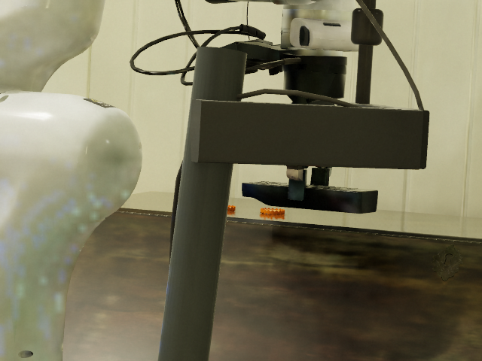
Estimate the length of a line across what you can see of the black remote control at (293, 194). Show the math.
Real size ≈ 16.8 cm
Endpoints: (241, 190), (377, 202)
Size in the image = sqrt((377 - 241)^2 + (202 - 190)^2) = 137 px
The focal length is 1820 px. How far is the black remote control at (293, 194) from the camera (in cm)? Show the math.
Depth = focal length * real size / size in the image = 1820 * 16.8 / 137 = 223.2 cm
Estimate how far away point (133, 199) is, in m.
2.466
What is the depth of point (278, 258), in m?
2.223
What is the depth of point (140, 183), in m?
2.646
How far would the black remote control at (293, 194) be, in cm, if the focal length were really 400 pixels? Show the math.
Depth = focal length * real size / size in the image = 400 * 16.8 / 137 = 49.1 cm
